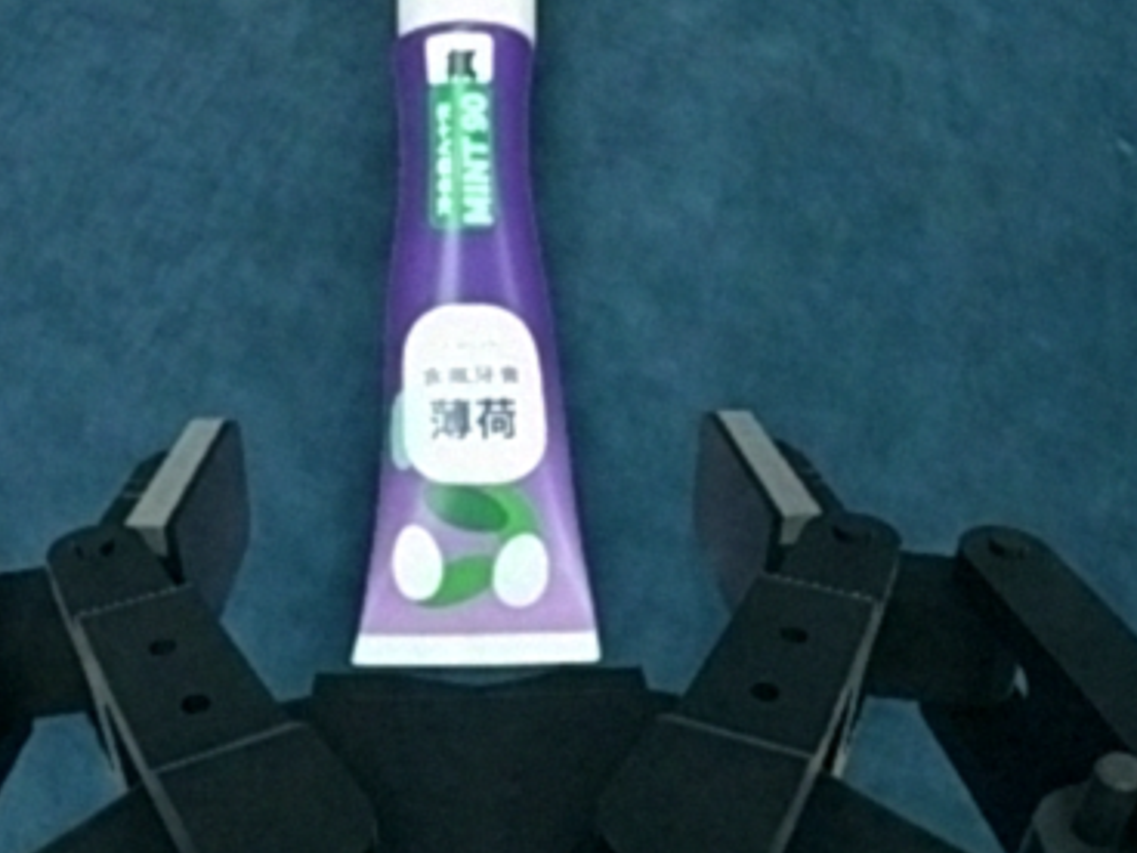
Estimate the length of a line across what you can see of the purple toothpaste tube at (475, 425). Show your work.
Real size: about 13.6 cm
Opposite edges: (475, 21), (475, 663)
Size in the image = 663 - 21 = 642 px
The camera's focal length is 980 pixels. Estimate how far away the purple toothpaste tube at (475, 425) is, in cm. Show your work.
Depth = focal length * real size / size in the image = 980 * 13.6 / 642 = 20.8 cm
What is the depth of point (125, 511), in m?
0.124
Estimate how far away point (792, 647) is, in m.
0.079
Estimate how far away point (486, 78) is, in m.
0.198
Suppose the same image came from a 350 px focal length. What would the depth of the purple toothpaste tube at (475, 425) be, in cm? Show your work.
Depth = focal length * real size / size in the image = 350 * 13.6 / 642 = 7.4 cm
